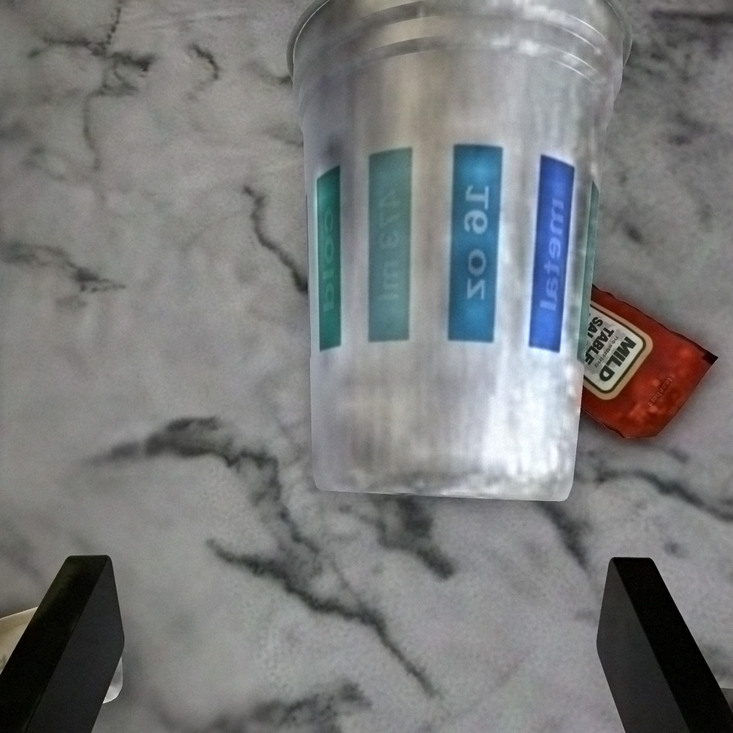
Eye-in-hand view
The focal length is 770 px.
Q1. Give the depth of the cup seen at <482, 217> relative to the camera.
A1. The cup seen at <482, 217> sits about 0.175m away.

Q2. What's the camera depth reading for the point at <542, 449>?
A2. Roughly 0.177m.

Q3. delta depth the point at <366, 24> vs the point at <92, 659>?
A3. The gap is 0.063m.

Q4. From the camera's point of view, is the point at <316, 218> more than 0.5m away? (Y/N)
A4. N

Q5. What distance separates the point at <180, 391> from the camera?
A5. 0.245m, roughly.

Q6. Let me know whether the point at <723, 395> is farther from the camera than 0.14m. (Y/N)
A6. Y

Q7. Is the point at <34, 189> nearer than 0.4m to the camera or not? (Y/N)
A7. Y

